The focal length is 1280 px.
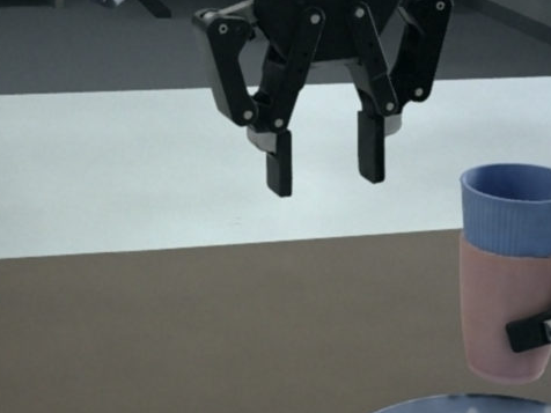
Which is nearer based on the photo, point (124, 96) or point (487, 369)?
point (487, 369)

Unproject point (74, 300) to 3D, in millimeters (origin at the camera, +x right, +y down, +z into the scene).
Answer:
(-175, 82, 1117)

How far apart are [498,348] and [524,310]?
36 mm

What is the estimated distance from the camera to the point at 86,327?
1065mm

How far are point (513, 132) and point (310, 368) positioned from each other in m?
0.770

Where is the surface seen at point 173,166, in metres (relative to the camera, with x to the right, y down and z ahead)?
(-0.119, -0.047, 1.492)

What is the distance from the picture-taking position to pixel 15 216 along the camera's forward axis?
131.1 centimetres

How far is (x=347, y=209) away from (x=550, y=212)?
1.777 feet

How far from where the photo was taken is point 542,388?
99.5cm

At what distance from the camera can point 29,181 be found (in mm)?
1420

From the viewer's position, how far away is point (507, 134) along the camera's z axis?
5.503 ft

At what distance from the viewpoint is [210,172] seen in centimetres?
147.4

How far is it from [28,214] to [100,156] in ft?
0.693

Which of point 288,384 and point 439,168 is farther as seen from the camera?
point 439,168

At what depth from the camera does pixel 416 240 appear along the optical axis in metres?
1.290

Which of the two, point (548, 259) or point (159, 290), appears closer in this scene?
point (548, 259)

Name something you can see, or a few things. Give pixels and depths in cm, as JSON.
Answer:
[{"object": "pink cup", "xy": [544, 279], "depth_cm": 86.2}, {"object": "blue cup", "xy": [533, 220], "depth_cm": 84.3}]

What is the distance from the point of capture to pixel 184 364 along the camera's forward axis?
39.70 inches
